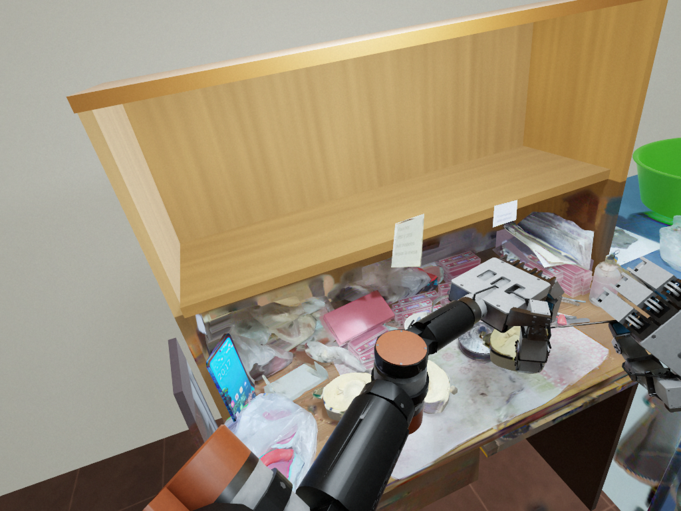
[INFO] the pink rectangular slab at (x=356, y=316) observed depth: 85 cm
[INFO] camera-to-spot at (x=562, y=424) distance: 115 cm
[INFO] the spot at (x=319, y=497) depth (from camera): 37 cm
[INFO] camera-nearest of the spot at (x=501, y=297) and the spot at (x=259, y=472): The spot at (x=259, y=472)
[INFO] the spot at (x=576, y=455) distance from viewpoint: 114 cm
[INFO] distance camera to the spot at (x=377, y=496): 38 cm
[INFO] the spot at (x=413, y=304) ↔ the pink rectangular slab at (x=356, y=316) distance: 14 cm
